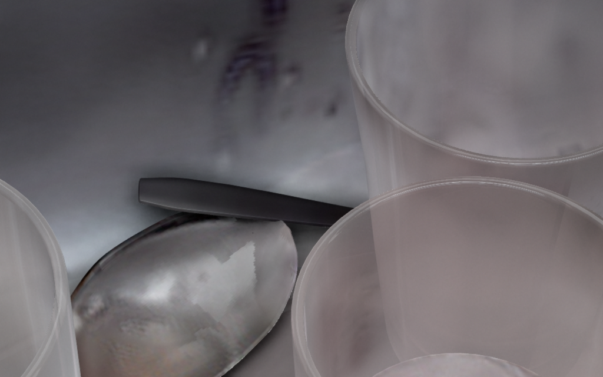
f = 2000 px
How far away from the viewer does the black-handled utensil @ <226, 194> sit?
49.8 centimeters.

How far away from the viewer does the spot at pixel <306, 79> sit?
50.3 centimeters.

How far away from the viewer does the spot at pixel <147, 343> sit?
48.5 centimeters.

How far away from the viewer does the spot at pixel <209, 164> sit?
50.9 centimeters.

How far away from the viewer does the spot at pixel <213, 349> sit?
48.3 centimeters.

